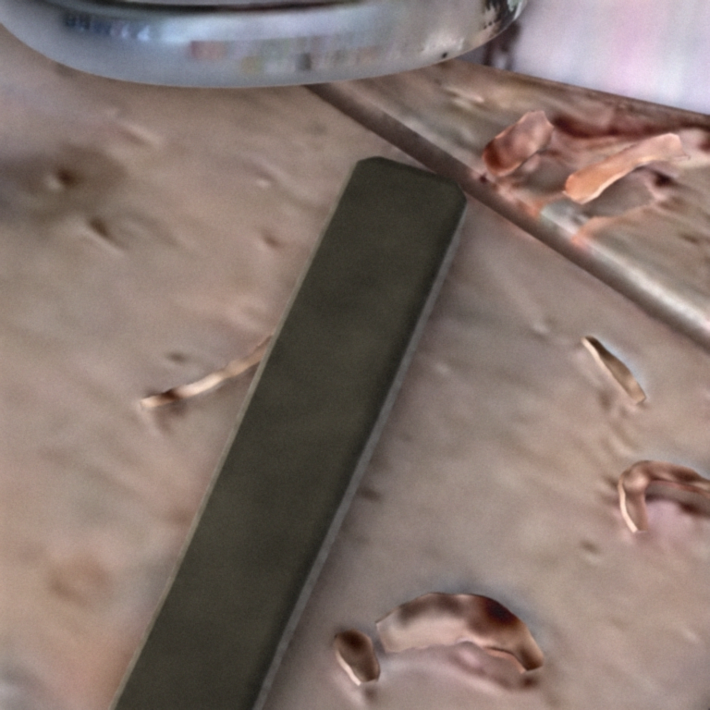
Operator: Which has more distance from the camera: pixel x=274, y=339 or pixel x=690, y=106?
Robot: pixel x=690, y=106
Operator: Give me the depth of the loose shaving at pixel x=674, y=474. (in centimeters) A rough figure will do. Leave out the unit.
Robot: 36
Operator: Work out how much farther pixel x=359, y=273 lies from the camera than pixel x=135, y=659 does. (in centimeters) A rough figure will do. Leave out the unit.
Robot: 6
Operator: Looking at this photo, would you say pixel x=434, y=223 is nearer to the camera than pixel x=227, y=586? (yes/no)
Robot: No.
